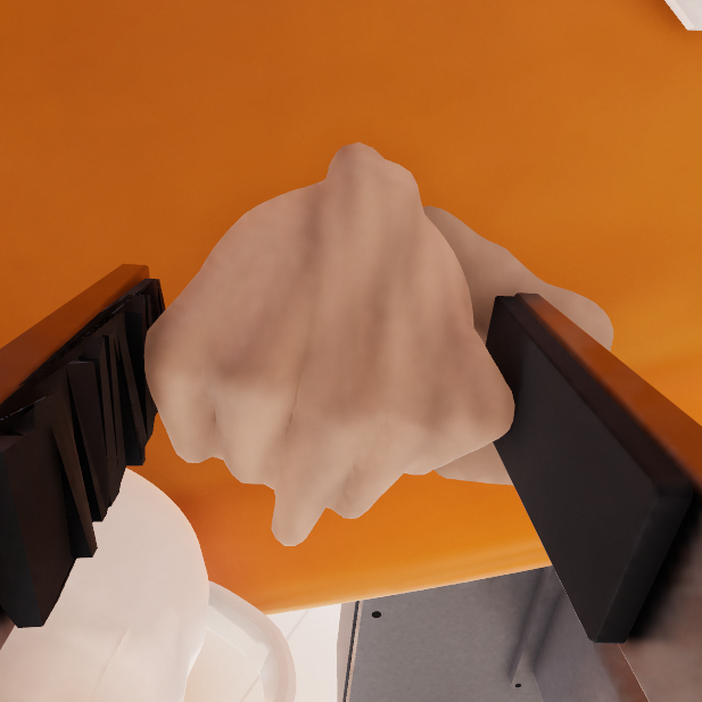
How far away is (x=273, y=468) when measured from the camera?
0.083 m

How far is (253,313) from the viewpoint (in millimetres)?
66

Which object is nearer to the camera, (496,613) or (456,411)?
(456,411)

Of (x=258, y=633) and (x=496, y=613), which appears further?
(x=496, y=613)

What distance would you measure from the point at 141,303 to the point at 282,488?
36mm

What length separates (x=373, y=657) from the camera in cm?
53.1

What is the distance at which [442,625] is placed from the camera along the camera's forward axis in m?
0.514

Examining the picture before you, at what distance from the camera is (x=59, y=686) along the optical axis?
0.308ft

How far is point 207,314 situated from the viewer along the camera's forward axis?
0.068 metres

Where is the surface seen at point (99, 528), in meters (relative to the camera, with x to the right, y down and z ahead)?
(-0.057, 0.040, 0.119)

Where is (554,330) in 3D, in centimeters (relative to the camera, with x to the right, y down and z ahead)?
(2.6, -0.3, 6.8)

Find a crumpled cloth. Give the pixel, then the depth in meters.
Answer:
[386, 353], 0.071 meters

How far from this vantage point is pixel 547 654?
501 millimetres

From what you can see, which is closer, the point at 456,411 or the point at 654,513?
the point at 654,513

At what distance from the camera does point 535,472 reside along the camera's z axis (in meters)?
0.063

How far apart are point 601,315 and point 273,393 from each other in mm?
53
